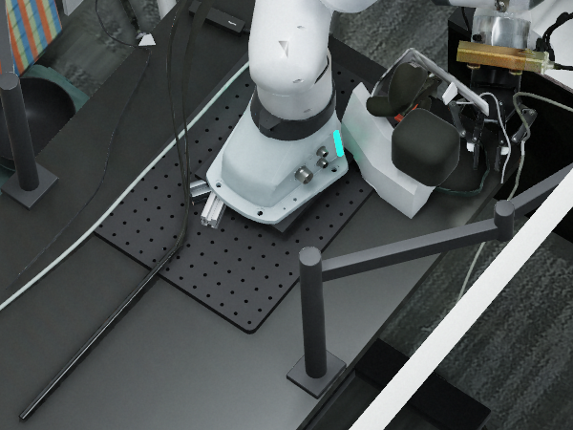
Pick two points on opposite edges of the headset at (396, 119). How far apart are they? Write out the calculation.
Real size ~ 19.3 cm
Edge pixels: (356, 87), (455, 167)
Size in the image = sqrt((455 - 356)**2 + (167 - 87)**2) = 127 px
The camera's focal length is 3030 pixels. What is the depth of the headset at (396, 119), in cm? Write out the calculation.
Depth = focal length * real size / size in the image = 3030 * 19.3 / 127 = 460.5 cm
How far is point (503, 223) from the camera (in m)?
4.168
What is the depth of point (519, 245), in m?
3.421
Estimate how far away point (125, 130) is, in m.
4.648
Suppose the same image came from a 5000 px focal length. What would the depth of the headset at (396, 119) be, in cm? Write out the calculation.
Depth = focal length * real size / size in the image = 5000 * 19.3 / 127 = 759.8 cm
